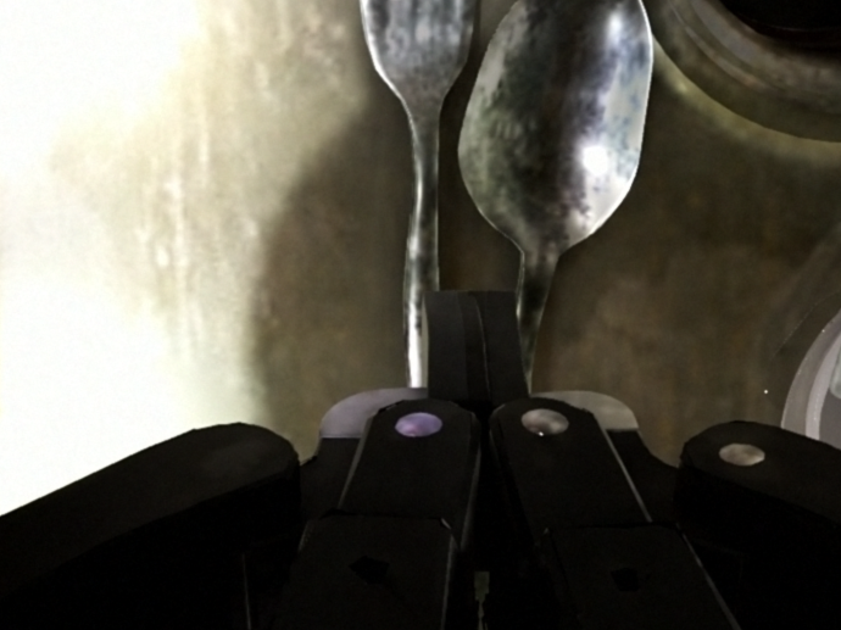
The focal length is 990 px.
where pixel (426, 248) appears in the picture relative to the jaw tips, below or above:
above
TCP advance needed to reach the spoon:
6.6 cm
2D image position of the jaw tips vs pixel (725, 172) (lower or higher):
lower
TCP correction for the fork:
left 0.8 cm; up 3.8 cm
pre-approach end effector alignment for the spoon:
right 2.3 cm; up 2.0 cm
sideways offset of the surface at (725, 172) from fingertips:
right 5.6 cm
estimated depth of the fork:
19.7 cm
